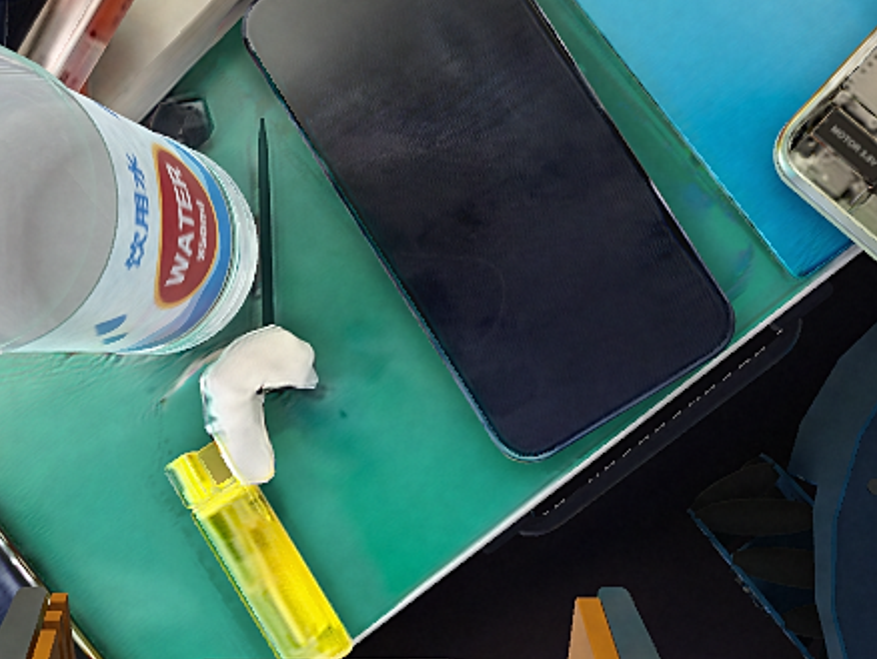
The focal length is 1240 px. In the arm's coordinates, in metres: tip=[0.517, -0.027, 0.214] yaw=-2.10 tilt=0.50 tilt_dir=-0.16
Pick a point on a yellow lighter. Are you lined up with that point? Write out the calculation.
Yellow lighter: at (275, 597)
Going straight down, the gripper lands at: (452, 490)
Offset right in the picture ~ -0.053 m
Offset up in the picture ~ -0.033 m
Picture right, in the arm's axes = (cos(yaw), sin(yaw)) = (cos(-2.10), sin(-2.10)) = (-0.505, -0.863)
Picture up, in the arm's axes = (-sin(yaw), cos(yaw)) = (0.863, -0.505)
Move = offset right * picture right + offset up * picture up = -0.053 * (-0.505, -0.863) + (-0.033) * (0.863, -0.505) = (-0.002, 0.062) m
Target = tip + move = (0.517, -0.027) + (-0.002, 0.062) = (0.515, 0.035) m
Distance to move = sqrt((-0.002)**2 + 0.062**2) = 0.062 m
Lined up (within 0.02 m)? 0.062 >= 0.02, so no
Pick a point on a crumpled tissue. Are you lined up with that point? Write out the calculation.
Crumpled tissue: at (223, 407)
Going straight down, the gripper lands at: (452, 490)
Offset right in the picture ~ -0.065 m
Offset up in the picture ~ 0.026 m
Picture right, in the arm's axes = (cos(yaw), sin(yaw)) = (cos(-2.10), sin(-2.10)) = (-0.505, -0.863)
Picture up, in the arm's axes = (-sin(yaw), cos(yaw)) = (0.863, -0.505)
Move = offset right * picture right + offset up * picture up = -0.065 * (-0.505, -0.863) + 0.026 * (0.863, -0.505) = (0.055, 0.043) m
Target = tip + move = (0.517, -0.027) + (0.055, 0.043) = (0.572, 0.016) m
Distance to move = sqrt(0.055**2 + 0.043**2) = 0.070 m
Lined up (within 0.02 m)? 0.070 >= 0.02, so no
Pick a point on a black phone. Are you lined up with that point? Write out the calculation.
Black phone: at (415, 9)
Going straight down, the gripper lands at: (452, 490)
Offset right in the picture ~ -0.010 m
Offset up in the picture ~ 0.142 m
Picture right, in the arm's axes = (cos(yaw), sin(yaw)) = (cos(-2.10), sin(-2.10)) = (-0.505, -0.863)
Picture up, in the arm's axes = (-sin(yaw), cos(yaw)) = (0.863, -0.505)
Move = offset right * picture right + offset up * picture up = -0.010 * (-0.505, -0.863) + 0.142 * (0.863, -0.505) = (0.128, -0.063) m
Target = tip + move = (0.517, -0.027) + (0.128, -0.063) = (0.645, -0.090) m
Distance to move = sqrt(0.128**2 + (-0.063)**2) = 0.143 m
Lined up (within 0.02 m)? 0.143 >= 0.02, so no
